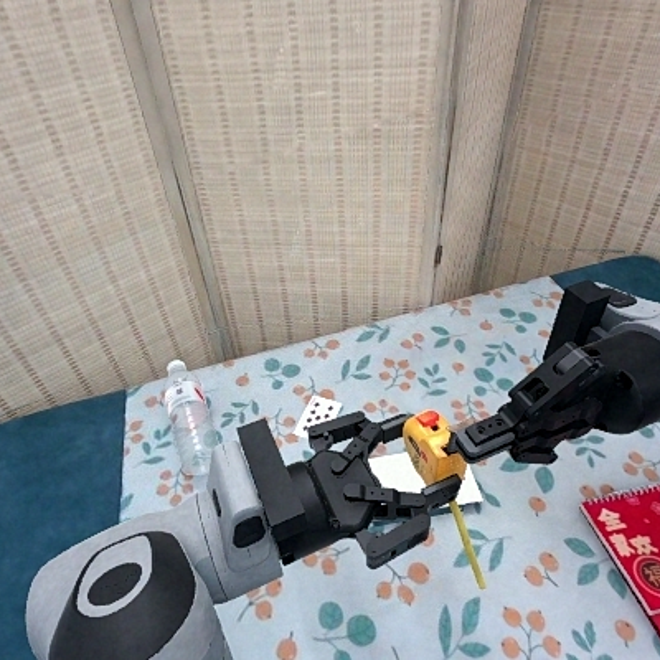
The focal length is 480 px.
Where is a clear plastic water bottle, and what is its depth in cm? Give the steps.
Location: (182, 406)
Edges: (170, 424), (211, 415)
Size in the image = √((211 − 170)² + (424 − 415)²) = 42 px
Actual size ≈ 6.4 cm
Depth = focal length × actual size / size in the image = 480 × 6.4 / 42 = 73.1 cm
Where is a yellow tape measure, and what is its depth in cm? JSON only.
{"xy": [426, 436], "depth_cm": 41.9}
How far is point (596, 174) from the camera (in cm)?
109.0
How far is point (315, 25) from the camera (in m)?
0.69
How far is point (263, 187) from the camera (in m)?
0.88
